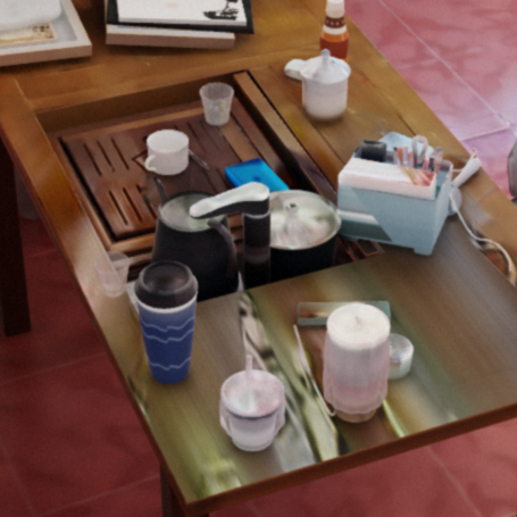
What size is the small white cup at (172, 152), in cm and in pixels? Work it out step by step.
Physical size ≈ 7.4 cm
Edges: (147, 152), (188, 152)
Apparent size = 188 − 147 = 41 px
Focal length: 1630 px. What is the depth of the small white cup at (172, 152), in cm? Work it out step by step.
Depth = focal length × physical size / apparent size = 1630 × 7.4 / 41 = 294.2 cm
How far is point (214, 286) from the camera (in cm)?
270.5
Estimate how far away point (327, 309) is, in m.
2.64
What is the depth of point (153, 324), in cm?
242.2
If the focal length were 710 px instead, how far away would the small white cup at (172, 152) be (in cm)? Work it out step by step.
Depth = focal length × physical size / apparent size = 710 × 7.4 / 41 = 128.1 cm
